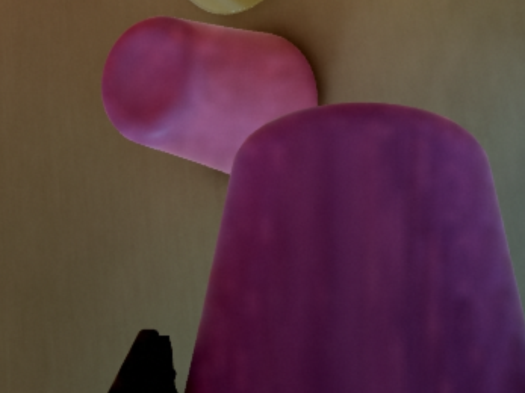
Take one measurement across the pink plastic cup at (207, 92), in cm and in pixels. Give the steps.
True span ≈ 6.2 cm
Edges: (185, 158), (230, 27)
Span in pixels = √((230 − 185)² + (158 − 27)²) = 139 px
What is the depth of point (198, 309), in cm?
36.8
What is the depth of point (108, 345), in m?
0.388
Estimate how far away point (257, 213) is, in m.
0.128
